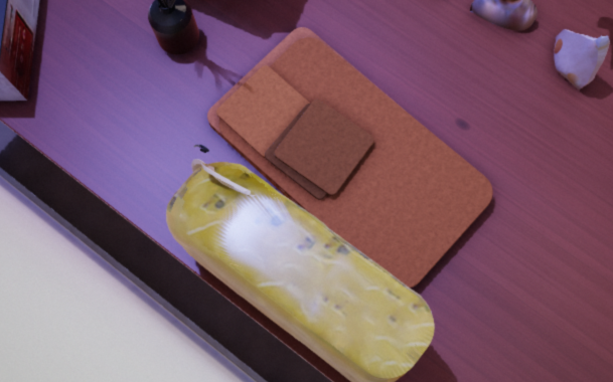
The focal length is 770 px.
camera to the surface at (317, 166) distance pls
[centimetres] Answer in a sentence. Measured from the camera, the surface at (317, 166) is 107 centimeters away.
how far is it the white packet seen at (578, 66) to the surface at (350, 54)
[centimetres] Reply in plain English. Straight-line distance, the white packet seen at (578, 66) to the surface at (350, 54): 33 centimeters.
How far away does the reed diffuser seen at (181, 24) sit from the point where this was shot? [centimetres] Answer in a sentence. Looking through the camera, the reed diffuser seen at (181, 24) is about 110 centimeters away.
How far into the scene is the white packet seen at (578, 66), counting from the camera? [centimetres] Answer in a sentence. The distance between the lens and the white packet seen at (578, 66) is 110 centimeters.
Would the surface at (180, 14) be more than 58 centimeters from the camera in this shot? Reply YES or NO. YES
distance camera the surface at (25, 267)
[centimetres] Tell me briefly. The depth of the surface at (25, 267) is 35 centimeters.
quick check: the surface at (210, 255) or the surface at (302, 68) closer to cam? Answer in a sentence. Of the surface at (302, 68) and the surface at (210, 255), the one nearer the lens is the surface at (210, 255).
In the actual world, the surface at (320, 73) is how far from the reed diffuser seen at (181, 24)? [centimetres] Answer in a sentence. The distance from the surface at (320, 73) to the reed diffuser seen at (181, 24) is 21 centimeters.
